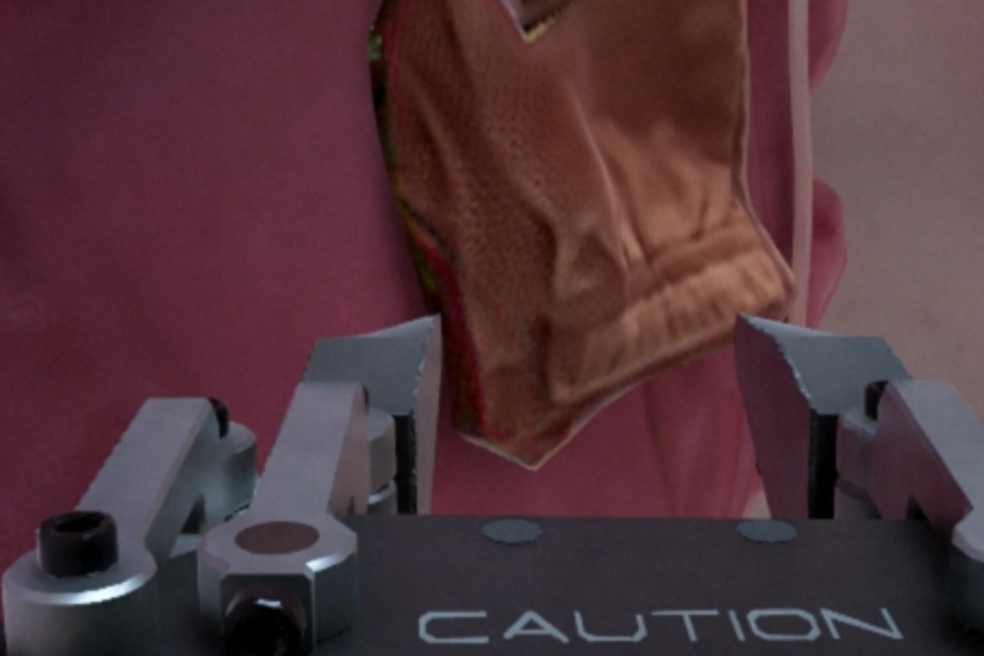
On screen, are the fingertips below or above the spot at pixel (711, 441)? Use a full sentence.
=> The fingertips appear above the spot at pixel (711, 441) in the image.
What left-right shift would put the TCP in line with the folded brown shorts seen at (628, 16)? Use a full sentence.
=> The left/right gap between the gripper fingers and the folded brown shorts seen at (628, 16) measures 0.020 m right.
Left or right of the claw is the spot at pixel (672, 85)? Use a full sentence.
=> In this image, the spot at pixel (672, 85) sits on the gripper's right.
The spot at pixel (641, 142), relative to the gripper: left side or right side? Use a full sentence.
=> The lateral correction needed for the spot at pixel (641, 142) is to the right.
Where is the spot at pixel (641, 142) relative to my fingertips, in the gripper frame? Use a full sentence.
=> The fingertips will meet the spot at pixel (641, 142) after a gripper-frame move of 0.024 m right, 0.016 m down and 0.240 m forward.
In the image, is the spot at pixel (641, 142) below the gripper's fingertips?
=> No.
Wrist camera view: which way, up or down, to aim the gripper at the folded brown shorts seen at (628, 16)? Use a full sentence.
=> In this camera frame, the fingers aim at the folded brown shorts seen at (628, 16) once they move up.
